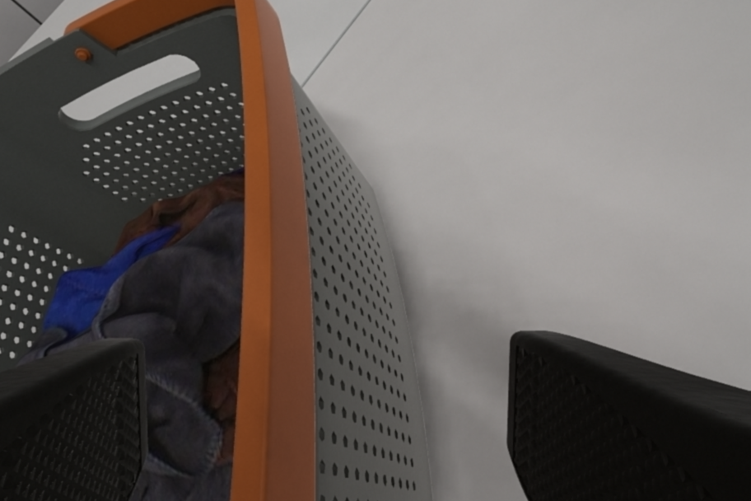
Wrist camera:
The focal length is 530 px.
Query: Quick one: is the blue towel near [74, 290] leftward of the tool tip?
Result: yes
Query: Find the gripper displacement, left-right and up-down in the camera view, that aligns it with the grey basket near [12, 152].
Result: 222 mm left, then 33 mm up
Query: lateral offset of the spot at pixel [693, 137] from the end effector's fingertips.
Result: 218 mm right
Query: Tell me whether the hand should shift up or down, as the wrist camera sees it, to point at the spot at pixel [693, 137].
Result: up
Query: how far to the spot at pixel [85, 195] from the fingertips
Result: approx. 385 mm
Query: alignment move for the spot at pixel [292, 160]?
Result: 14 mm left, then 33 mm up
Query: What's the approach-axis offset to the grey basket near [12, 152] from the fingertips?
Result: approx. 290 mm
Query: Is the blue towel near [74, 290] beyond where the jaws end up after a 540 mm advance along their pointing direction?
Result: no
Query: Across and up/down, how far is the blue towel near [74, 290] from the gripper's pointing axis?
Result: 168 mm left, then 57 mm down
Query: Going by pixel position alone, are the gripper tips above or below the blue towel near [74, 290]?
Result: below
